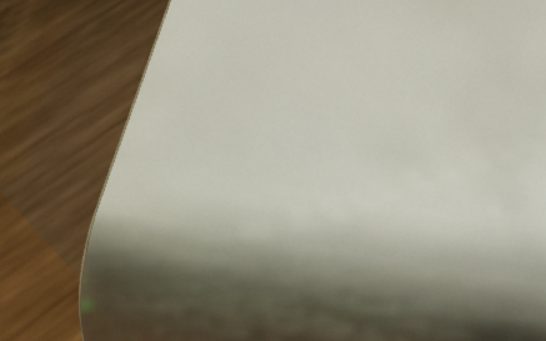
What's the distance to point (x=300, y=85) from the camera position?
about 1142 mm
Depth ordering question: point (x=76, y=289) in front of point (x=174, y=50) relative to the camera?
no
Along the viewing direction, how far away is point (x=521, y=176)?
about 1093 mm
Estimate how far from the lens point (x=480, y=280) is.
about 1047 mm
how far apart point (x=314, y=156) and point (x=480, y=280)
about 143 mm
